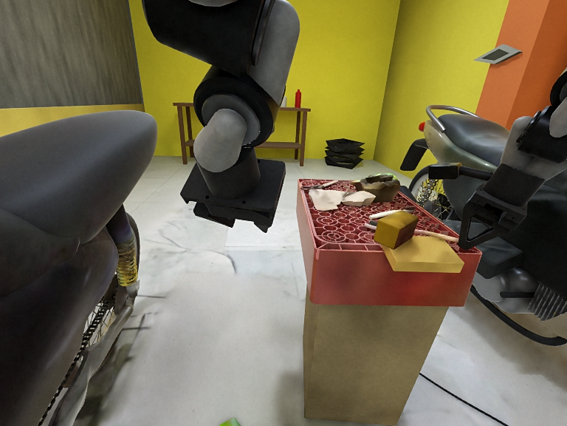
Of the spot at (540,425) and the white rag seen at (355,197), the shallower in depth is the white rag seen at (355,197).
In camera coordinates, the dark yellow sponge seen at (393,231) has a depth of 42.4cm.
The distance between the lens and the pale yellow sponge seen at (427,259) is 41.8cm.
